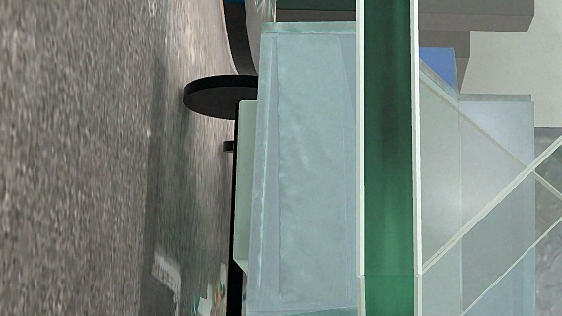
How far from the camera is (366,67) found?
105 mm

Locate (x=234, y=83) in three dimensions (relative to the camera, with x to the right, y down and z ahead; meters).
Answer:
(-0.018, -0.029, 0.458)

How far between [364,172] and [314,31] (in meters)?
0.308

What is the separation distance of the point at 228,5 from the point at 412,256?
19.55 inches

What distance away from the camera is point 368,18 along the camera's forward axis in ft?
0.349

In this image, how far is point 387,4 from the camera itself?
4.19 inches

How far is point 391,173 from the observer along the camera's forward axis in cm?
10.3

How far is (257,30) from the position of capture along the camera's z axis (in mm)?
644

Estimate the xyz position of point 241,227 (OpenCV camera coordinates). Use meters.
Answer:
(-0.014, 0.025, 0.420)

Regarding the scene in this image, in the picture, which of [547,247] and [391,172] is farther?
[547,247]

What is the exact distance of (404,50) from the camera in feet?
0.345

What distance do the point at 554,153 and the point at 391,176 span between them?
46.9 cm

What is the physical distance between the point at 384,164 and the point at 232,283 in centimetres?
36.1

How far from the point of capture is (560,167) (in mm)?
554

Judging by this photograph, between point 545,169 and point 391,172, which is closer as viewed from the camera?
point 391,172

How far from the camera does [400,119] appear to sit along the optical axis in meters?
0.104

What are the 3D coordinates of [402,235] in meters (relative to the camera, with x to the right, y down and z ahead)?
(0.011, 0.007, 0.101)

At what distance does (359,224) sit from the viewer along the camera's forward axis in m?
0.102
